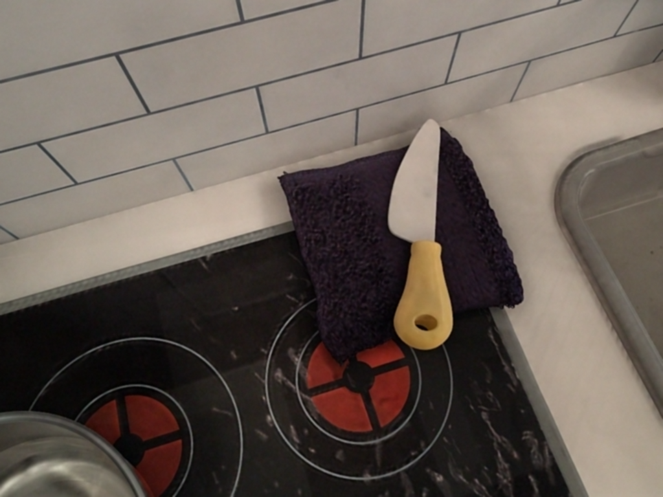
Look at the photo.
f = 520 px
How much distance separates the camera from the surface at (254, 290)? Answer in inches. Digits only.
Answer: 11
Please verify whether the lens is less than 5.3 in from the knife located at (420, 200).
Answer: no
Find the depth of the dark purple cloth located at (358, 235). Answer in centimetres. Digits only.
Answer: 26
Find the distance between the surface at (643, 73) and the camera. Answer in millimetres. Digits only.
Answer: 325
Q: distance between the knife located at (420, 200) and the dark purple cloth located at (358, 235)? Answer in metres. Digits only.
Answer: 0.04
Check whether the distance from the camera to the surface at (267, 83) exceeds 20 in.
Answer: no
